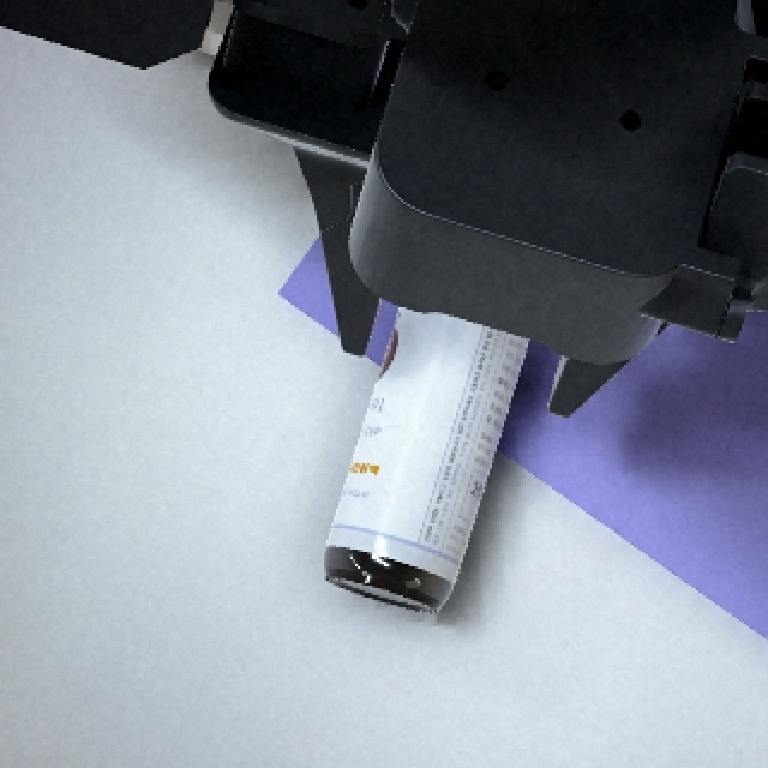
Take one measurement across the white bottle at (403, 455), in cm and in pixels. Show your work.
True size ≈ 2.4 cm
Edge pixels: (357, 441), (486, 480)
Apparent size = √((486 - 357)² + (480 - 441)²) = 135 px
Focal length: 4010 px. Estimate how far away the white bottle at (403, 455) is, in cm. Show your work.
Distance from the camera = focal length × true size / apparent size = 4010 × 2.4 / 135 = 71.3 cm
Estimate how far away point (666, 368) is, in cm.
73.6
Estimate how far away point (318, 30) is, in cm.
62.1
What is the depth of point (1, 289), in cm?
72.5
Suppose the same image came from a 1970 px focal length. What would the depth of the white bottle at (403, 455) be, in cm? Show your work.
Distance from the camera = focal length × true size / apparent size = 1970 × 2.4 / 135 = 35.0 cm
